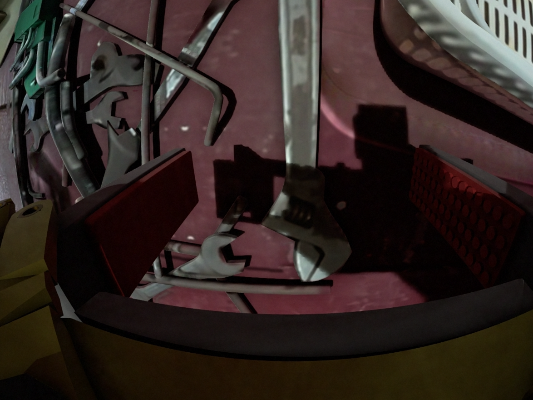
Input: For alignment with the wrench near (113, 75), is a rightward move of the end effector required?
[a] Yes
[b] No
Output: b
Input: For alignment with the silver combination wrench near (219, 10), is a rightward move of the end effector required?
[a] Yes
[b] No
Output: b
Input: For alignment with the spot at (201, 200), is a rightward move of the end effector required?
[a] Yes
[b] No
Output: b
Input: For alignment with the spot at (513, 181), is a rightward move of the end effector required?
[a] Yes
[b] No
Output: a
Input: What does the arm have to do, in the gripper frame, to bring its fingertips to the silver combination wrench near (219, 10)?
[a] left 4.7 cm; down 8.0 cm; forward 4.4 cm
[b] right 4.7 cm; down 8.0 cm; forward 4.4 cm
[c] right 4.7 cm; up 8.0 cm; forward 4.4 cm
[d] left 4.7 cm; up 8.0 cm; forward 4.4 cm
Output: d
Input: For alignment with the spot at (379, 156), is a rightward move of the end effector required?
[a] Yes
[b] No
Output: a
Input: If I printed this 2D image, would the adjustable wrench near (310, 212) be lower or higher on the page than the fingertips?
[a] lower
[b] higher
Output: a
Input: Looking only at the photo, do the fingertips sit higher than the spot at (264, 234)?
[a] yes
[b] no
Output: a
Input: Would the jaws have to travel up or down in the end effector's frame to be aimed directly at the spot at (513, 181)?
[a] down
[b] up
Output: a
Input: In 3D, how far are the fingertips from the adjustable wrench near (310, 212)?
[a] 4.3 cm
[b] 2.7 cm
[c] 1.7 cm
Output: a
